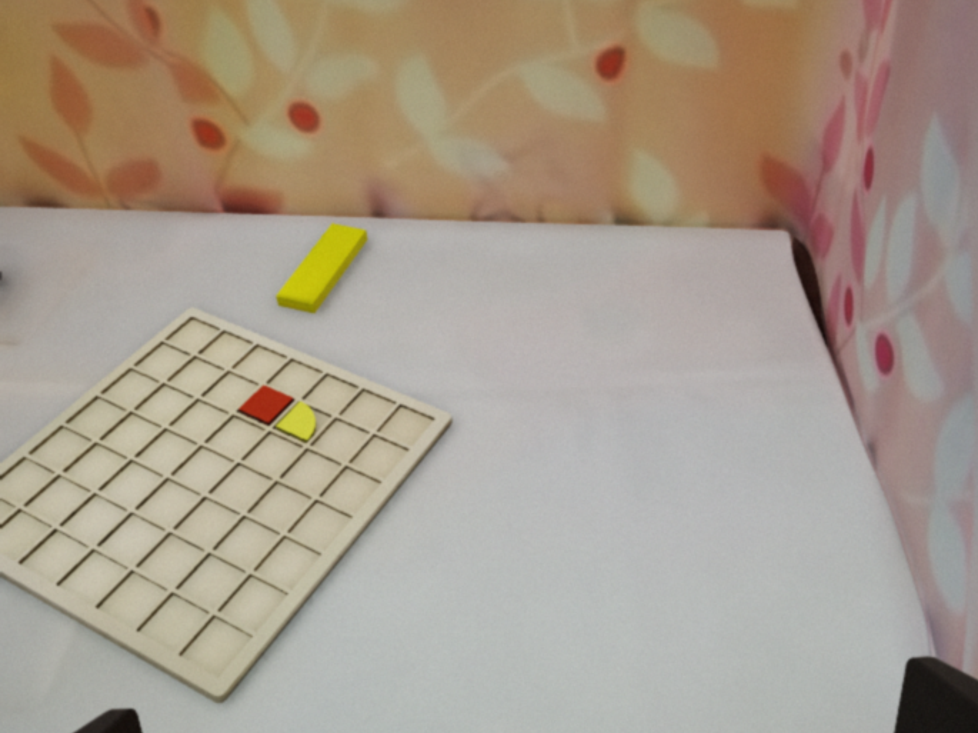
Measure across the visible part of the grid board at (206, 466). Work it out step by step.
Real size ≈ 22.0 cm
Opposite edges: (79, 622), (301, 352)
Size in pixels = √((301 - 79)² + (622 - 352)²) = 350 px
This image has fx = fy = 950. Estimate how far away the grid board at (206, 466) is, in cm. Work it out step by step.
Depth = focal length · real size / size in pixels = 950 · 22.0 / 350 = 59.7 cm
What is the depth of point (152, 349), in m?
0.648
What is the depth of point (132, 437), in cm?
59.6
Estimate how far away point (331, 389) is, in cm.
62.6
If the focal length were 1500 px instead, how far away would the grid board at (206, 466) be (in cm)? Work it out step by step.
Depth = focal length · real size / size in pixels = 1500 · 22.0 / 350 = 94.3 cm
